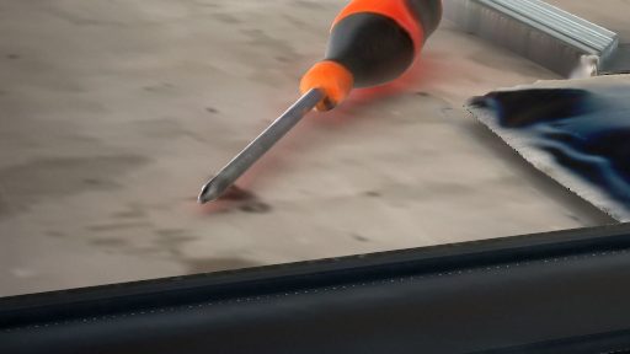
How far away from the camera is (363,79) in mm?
620

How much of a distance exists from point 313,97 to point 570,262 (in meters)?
0.196

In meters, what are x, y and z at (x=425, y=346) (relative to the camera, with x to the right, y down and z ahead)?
(0.022, 0.035, 0.357)

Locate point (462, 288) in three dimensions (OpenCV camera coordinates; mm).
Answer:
(33, 25, 387)

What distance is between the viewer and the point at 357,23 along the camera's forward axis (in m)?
0.629

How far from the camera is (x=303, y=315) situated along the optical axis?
0.368m

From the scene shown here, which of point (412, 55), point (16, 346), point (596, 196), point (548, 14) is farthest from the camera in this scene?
point (548, 14)

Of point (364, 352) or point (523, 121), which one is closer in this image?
point (364, 352)

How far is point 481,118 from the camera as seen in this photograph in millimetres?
594

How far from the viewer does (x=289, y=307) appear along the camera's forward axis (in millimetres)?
371

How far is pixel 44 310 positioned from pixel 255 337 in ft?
0.149

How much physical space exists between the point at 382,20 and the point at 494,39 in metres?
0.104

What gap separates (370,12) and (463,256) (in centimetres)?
24.2

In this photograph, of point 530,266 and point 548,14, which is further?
point 548,14

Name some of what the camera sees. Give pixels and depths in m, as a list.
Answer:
- orange handled screwdriver (394, 42): 0.632 m

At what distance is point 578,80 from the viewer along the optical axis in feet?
1.915

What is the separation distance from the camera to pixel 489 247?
0.412m

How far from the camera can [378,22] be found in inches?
24.87
